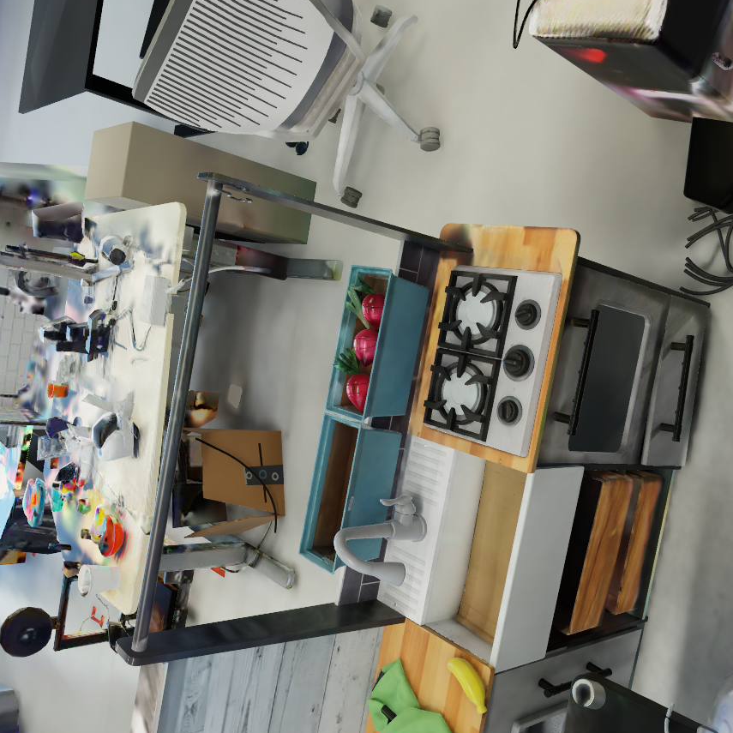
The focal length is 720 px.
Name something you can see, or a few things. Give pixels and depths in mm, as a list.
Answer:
- oven drawer [685, 333]: 1456 mm
- yellow banana [462, 670]: 1187 mm
- red vegetables [375, 310]: 1230 mm
- green cloth [409, 732]: 1248 mm
- toy radish [357, 387]: 1238 mm
- tap [395, 572]: 1156 mm

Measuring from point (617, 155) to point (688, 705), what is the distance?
4.003 ft

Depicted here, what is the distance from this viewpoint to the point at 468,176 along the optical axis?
6.772ft

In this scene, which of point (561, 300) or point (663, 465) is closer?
point (561, 300)

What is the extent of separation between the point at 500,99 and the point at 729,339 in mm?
926

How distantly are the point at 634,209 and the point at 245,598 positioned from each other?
74.89 inches

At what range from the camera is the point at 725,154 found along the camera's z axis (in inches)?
58.08

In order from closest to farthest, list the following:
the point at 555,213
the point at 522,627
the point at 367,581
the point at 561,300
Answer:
the point at 561,300
the point at 522,627
the point at 367,581
the point at 555,213

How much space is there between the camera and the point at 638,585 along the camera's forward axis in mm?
1531

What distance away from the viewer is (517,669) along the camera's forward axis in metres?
1.239

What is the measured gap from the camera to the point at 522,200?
191.8 cm

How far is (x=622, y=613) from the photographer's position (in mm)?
1566

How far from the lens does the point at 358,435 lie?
4.001ft

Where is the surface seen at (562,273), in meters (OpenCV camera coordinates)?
(0.311, -0.147, 1.149)

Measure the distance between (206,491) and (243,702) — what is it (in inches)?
48.27

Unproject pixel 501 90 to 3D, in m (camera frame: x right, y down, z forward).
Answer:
(0.373, -0.765, 2.005)

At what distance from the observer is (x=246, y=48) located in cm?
172.3

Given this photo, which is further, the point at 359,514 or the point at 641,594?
the point at 641,594
